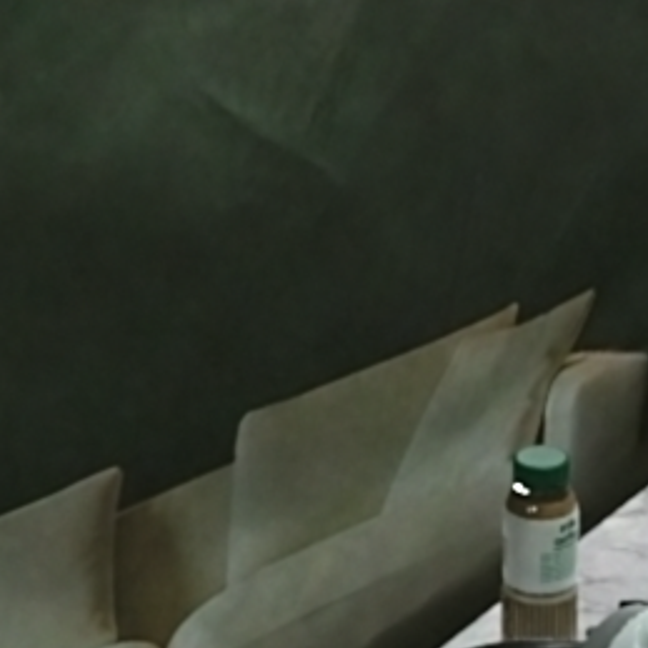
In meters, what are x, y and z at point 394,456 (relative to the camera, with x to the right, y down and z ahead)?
(0.055, 0.105, 2.563)

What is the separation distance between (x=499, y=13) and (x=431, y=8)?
0.089 metres

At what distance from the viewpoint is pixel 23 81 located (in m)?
2.092

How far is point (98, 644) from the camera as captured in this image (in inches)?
92.39

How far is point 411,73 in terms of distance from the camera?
2.374m

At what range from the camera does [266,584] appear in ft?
8.172

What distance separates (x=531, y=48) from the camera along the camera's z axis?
2.494m

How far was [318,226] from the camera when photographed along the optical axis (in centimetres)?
235.1

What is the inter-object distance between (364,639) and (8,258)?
616 mm

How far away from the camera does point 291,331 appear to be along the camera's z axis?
238.6 cm

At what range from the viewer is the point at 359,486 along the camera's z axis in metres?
2.541

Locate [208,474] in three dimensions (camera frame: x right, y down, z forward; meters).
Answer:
(-0.085, 0.111, 2.386)

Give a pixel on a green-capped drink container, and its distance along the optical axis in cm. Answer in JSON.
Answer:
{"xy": [541, 574], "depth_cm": 224.9}

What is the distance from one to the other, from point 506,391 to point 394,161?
0.335 m

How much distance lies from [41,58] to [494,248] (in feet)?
1.870
